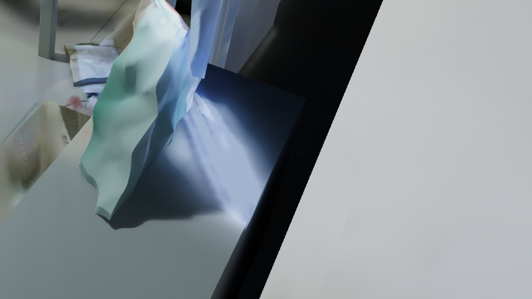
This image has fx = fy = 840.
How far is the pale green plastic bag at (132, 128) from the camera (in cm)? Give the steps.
True size ≈ 39.6 cm
Opposite edges: (97, 212), (181, 16)
Size in pixels = √((181 - 97)² + (212 - 16)²) = 213 px
Distance from the camera = focal length · true size / size in pixels = 840 · 39.6 / 213 = 156.2 cm
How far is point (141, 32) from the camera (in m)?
1.567
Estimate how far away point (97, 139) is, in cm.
158.1
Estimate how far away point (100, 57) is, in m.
2.625
